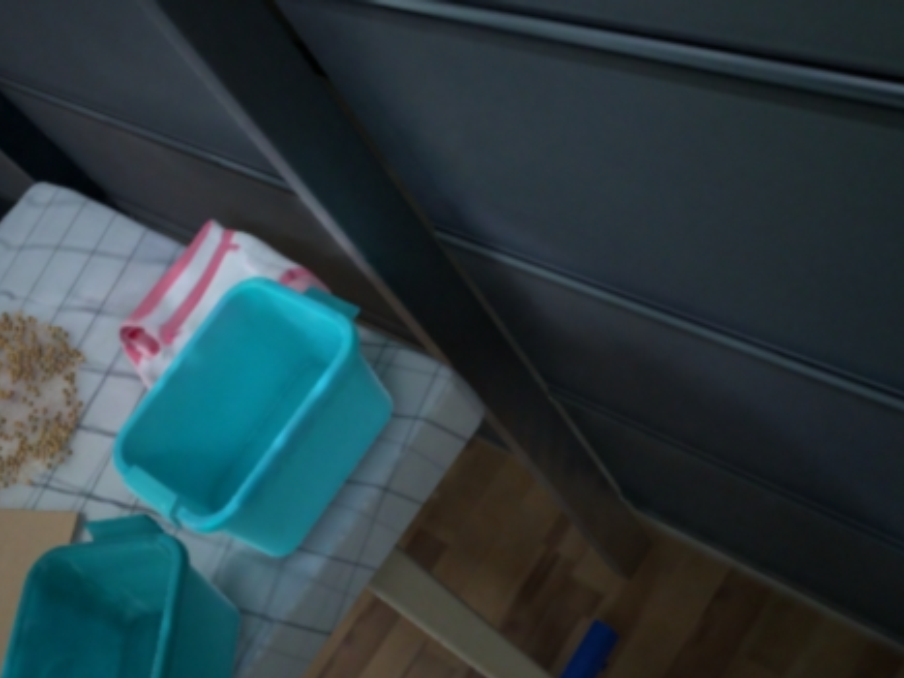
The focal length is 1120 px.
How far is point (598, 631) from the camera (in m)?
1.468
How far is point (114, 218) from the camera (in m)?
1.182
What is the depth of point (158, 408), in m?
0.868
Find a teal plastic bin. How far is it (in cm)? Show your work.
Position in the image: (272, 366)
Opposite edges: (180, 528), (343, 300)
Span in the image = √((343 - 180)² + (528 - 300)²) = 280 px
Actual span ≈ 21.4 cm
Depth = focal length × actual span / span in the image = 1120 × 21.4 / 280 = 85.6 cm
